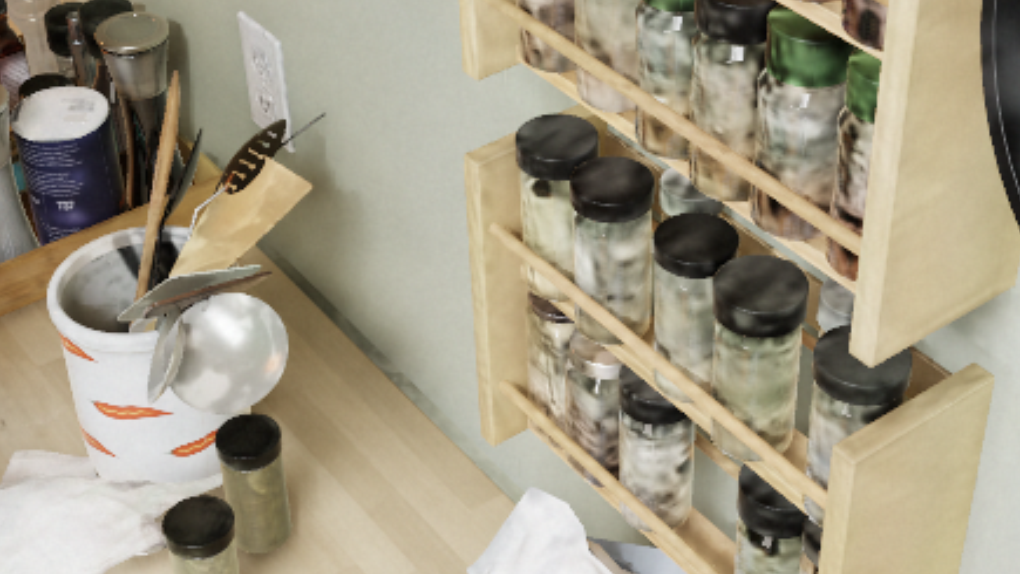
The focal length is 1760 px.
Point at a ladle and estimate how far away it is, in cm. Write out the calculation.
Pixel: (238, 352)
Opposite edges: (221, 414), (240, 293)
Apparent span = sqrt((240 - 221)**2 + (414 - 293)**2) = 122 px
True span ~ 8.9 cm
Distance = focal length * true span / apparent span = 1760 * 8.9 / 122 = 128.4 cm
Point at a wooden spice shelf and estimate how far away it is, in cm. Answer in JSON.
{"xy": [894, 481], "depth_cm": 86.1}
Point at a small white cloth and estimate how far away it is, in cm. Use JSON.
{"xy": [59, 521], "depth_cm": 130.7}
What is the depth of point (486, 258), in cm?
107.1
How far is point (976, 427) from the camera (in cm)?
88.6
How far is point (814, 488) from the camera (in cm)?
88.0
